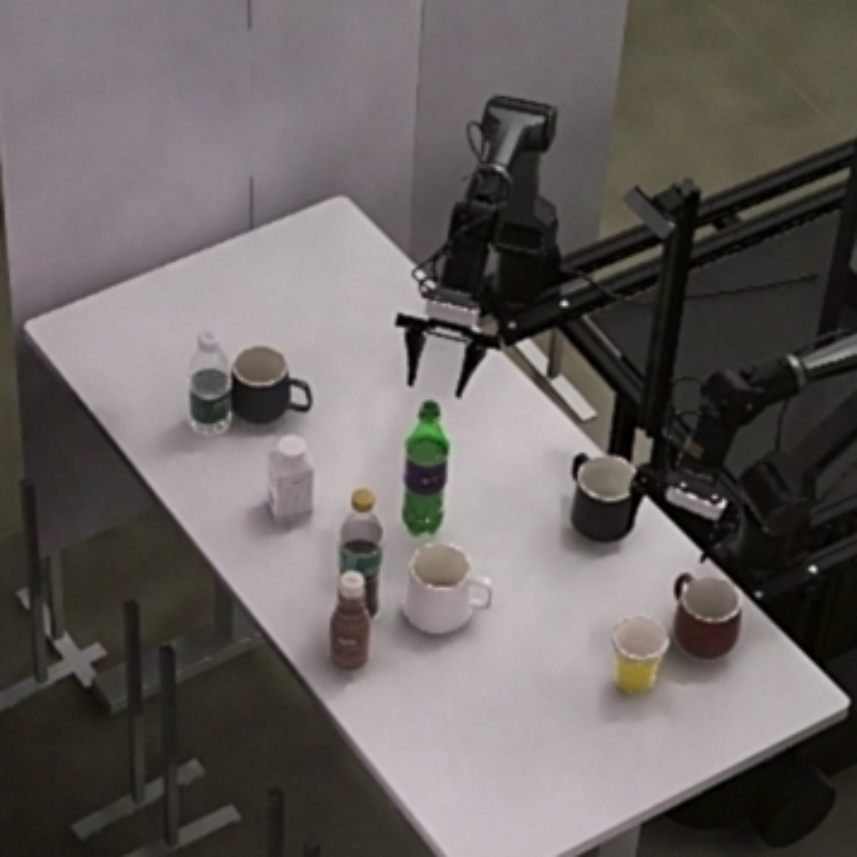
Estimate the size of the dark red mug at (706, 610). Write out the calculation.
Physical size ≈ 11.6 cm
Edge pixels: (704, 661), (709, 575)
Apparent size = √((709 − 704)² + (661 − 575)²) = 86 px
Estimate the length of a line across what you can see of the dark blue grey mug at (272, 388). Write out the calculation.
Physical size ≈ 10.6 cm
Edge pixels: (272, 349), (272, 423)
Apparent size = 423 − 349 = 74 px
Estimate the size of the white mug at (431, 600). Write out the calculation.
Physical size ≈ 11.0 cm
Edge pixels: (411, 621), (469, 563)
Apparent size = √((469 − 411)² + (621 − 563)²) = 82 px
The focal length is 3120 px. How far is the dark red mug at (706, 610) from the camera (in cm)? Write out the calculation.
Distance from the camera = focal length × physical size ÷ apparent size = 3120 × 11.6 ÷ 86 = 420.8 cm
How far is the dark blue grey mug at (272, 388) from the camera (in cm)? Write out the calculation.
Distance from the camera = focal length × physical size ÷ apparent size = 3120 × 10.6 ÷ 74 = 446.9 cm
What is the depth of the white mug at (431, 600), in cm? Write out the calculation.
Distance from the camera = focal length × physical size ÷ apparent size = 3120 × 11.0 ÷ 82 = 418.5 cm
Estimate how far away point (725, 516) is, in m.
4.125
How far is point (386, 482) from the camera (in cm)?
441.9
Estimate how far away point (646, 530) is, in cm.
437.3
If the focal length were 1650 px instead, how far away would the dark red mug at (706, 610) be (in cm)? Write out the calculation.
Distance from the camera = focal length × physical size ÷ apparent size = 1650 × 11.6 ÷ 86 = 222.6 cm
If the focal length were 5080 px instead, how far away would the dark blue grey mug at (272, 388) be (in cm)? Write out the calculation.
Distance from the camera = focal length × physical size ÷ apparent size = 5080 × 10.6 ÷ 74 = 727.7 cm
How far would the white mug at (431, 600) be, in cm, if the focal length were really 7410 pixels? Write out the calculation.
Distance from the camera = focal length × physical size ÷ apparent size = 7410 × 11.0 ÷ 82 = 994.0 cm
